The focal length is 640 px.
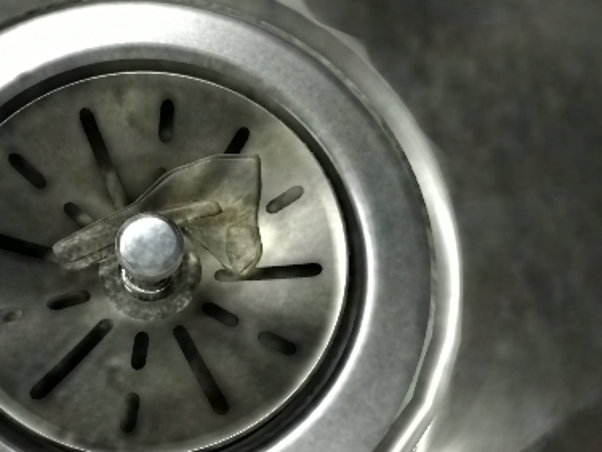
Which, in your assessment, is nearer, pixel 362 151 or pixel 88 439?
pixel 88 439

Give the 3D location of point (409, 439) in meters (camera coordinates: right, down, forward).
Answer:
(0.020, 0.040, 0.120)

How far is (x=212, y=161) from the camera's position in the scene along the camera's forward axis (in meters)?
0.145

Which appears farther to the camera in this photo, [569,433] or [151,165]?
[151,165]

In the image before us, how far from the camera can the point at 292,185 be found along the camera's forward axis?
0.142m

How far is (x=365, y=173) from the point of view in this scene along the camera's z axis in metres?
0.141

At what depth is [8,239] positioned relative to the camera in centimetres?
12.8

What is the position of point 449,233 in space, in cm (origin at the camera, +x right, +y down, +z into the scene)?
(3.1, 0.2, 13.7)

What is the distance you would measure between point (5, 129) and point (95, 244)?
30mm

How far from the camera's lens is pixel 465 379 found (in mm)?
126

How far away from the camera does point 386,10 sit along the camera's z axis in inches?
5.97

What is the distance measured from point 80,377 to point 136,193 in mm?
44

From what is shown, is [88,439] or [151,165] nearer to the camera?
[88,439]

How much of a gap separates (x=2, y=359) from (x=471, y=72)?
0.118m

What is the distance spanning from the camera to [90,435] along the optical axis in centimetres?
11.3

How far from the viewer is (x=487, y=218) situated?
0.139 metres

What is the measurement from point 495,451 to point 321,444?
3.2 centimetres
